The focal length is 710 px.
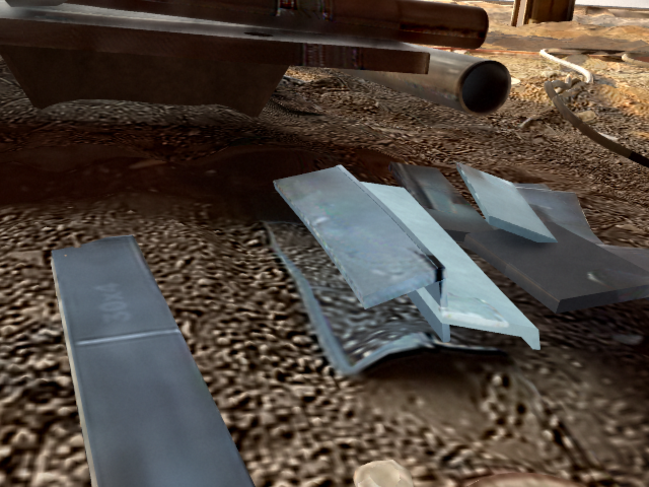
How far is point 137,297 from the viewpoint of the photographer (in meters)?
0.22

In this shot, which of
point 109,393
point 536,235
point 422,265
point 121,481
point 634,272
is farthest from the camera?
point 536,235

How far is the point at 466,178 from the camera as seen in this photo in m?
0.31

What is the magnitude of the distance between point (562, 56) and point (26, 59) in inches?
35.00

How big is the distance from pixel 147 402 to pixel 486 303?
0.367 ft

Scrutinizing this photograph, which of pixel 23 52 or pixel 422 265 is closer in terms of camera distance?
pixel 422 265

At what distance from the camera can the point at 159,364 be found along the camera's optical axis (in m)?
0.19

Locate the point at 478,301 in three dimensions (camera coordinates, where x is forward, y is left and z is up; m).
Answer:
(0.228, -0.049, -0.019)

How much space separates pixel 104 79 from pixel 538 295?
0.33 meters

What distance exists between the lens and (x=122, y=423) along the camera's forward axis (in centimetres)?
16.3

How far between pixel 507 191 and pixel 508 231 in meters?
0.04

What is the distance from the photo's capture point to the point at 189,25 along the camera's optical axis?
387 mm

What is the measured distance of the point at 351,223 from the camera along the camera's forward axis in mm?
250

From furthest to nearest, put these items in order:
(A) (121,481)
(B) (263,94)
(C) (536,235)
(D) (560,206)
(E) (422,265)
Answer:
(B) (263,94) > (D) (560,206) > (C) (536,235) > (E) (422,265) > (A) (121,481)

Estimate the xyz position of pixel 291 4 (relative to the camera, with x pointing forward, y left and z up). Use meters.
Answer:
(0.403, 0.019, 0.136)

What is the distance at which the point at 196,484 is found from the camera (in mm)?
146

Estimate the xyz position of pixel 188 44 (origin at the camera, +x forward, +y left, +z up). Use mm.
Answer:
(349, 67, 99)

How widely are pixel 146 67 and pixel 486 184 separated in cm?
24.8

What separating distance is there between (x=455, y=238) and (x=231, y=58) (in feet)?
0.48

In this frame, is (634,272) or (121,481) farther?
(634,272)

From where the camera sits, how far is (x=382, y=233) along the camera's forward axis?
24.1cm

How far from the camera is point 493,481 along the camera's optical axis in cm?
16.8
